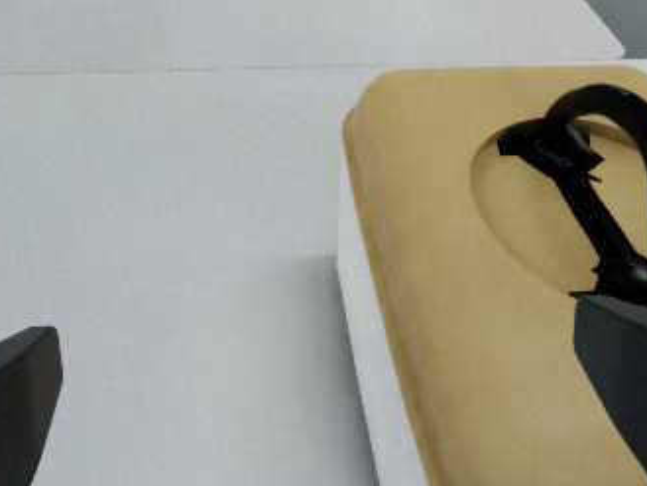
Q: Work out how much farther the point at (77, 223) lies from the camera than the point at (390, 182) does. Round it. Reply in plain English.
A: 17 centimeters.
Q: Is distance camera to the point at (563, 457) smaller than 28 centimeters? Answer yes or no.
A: Yes.
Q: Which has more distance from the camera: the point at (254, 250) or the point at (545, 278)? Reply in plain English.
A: It would be the point at (254, 250).
